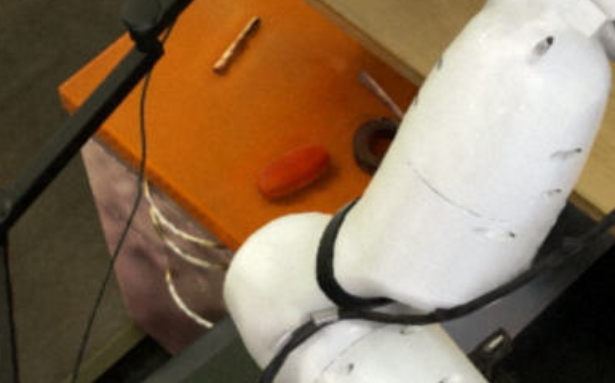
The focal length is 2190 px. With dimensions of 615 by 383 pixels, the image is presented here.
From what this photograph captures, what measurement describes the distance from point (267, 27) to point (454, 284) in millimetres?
1183

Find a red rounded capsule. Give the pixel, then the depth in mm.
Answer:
(294, 171), 2333 mm

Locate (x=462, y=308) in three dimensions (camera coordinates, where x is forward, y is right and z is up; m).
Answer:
(1.328, 0.094, -0.071)

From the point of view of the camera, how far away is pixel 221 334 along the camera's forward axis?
1.907 meters

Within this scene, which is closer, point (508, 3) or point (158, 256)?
point (508, 3)

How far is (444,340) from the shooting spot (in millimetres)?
1417

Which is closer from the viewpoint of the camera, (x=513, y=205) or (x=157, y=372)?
(x=513, y=205)

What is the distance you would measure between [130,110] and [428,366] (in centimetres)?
108.9

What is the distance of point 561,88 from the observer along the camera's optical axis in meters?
1.240

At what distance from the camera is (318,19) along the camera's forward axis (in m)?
2.468

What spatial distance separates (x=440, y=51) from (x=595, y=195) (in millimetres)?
223

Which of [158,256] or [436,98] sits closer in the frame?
[436,98]

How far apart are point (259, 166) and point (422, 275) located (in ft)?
3.474

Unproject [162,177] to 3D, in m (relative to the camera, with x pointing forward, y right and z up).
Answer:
(2.370, -0.157, 0.015)

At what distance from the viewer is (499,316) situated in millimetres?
2736

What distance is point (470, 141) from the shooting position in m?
1.259

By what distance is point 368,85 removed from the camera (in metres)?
2.409

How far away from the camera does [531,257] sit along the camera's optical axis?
133.2cm
